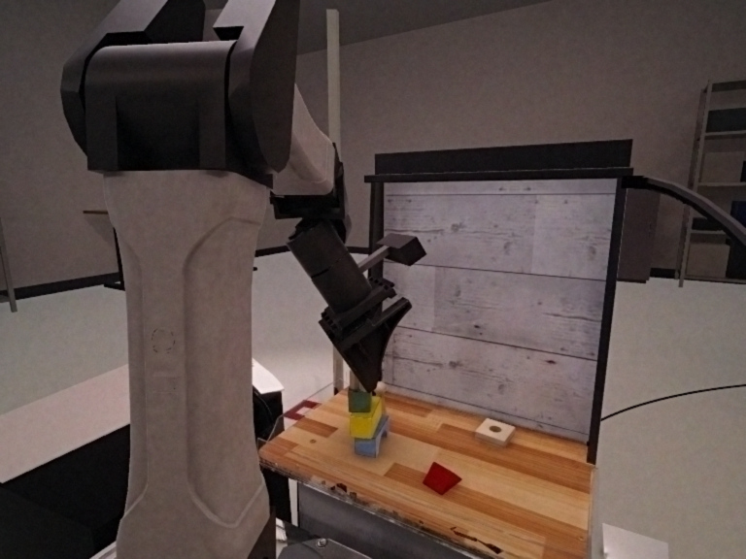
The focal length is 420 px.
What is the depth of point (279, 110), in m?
0.222
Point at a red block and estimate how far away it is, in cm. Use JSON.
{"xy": [436, 472], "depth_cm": 49.7}
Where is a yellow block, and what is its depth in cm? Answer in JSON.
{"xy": [361, 428], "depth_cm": 53.5}
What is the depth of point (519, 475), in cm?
51.2
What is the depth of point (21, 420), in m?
0.731
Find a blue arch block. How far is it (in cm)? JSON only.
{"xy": [371, 449], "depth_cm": 54.4}
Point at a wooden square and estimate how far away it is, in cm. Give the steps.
Position in the image: (493, 438)
Edges: (479, 427), (511, 438)
Apparent size = sqrt((511 - 479)**2 + (438 - 427)**2) = 34 px
Physical size ~ 4.5 cm
Distance from the camera = focal length * physical size / apparent size = 420 * 4.5 / 34 = 55.6 cm
